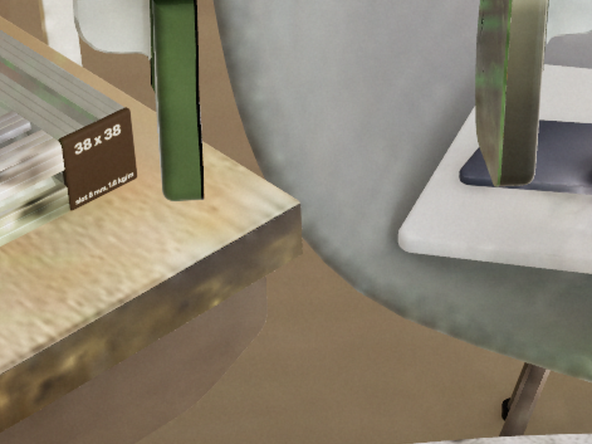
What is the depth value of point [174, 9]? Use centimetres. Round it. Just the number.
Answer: 28
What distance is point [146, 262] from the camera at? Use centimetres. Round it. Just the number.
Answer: 76
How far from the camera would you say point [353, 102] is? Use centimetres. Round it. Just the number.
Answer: 122
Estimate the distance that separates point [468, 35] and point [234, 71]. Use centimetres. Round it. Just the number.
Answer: 35
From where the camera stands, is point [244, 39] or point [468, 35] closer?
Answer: point [244, 39]
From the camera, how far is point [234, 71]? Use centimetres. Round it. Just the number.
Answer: 106
